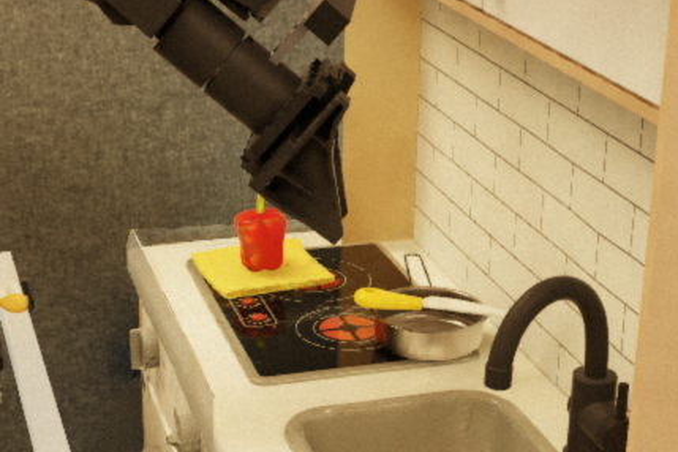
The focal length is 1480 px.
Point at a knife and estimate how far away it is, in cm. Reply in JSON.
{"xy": [372, 301], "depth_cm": 121.3}
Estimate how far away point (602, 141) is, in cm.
106.2
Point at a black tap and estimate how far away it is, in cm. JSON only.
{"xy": [612, 432], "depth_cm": 100.9}
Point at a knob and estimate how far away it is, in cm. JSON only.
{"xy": [190, 448], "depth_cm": 118.3}
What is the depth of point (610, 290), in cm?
107.1
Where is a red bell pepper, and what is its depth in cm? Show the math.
Location: (255, 241)
Edge pixels: (237, 233), (286, 233)
Span in pixels = 286 − 237 = 49 px
Real span ≈ 4.4 cm
Distance from the camera = focal length × real span / span in pixels = 1480 × 4.4 / 49 = 132.9 cm
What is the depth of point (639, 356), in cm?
87.3
